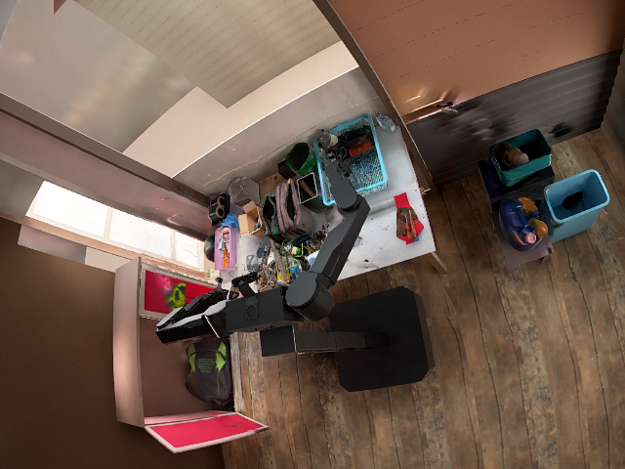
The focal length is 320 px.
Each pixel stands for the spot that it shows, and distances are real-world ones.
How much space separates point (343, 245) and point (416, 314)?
1.05 meters

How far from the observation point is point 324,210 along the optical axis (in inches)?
62.68

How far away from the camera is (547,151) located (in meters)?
1.40

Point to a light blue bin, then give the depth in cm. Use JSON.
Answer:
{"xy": [557, 227], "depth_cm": 145.1}

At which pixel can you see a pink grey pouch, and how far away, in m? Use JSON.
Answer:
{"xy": [284, 210], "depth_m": 1.555}

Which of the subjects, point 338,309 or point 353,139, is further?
point 338,309

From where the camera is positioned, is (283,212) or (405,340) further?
(405,340)

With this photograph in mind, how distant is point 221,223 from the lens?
188.9cm

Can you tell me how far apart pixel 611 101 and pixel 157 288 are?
3.51 metres

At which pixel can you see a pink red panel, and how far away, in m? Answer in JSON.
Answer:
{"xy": [171, 436], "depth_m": 1.733}

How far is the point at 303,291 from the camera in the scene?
980 mm

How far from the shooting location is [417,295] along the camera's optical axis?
1961 mm

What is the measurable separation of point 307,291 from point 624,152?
2.29 m

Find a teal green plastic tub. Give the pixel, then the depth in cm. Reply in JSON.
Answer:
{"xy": [525, 139], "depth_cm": 149.6}

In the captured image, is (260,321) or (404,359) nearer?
(260,321)

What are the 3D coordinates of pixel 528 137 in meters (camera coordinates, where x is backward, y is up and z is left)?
(-1.480, 0.545, -1.214)

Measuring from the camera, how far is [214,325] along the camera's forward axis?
1.15 m

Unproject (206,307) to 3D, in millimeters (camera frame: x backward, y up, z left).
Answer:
(-1569, -372, 542)

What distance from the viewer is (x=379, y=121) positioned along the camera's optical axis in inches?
59.96

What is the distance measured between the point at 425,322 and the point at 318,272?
124.1 cm

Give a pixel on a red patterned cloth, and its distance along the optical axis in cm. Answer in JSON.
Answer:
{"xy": [403, 203], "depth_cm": 138.6}

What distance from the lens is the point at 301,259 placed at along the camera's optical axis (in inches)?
61.63

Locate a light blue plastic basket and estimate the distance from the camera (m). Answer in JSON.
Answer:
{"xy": [340, 126], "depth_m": 1.545}
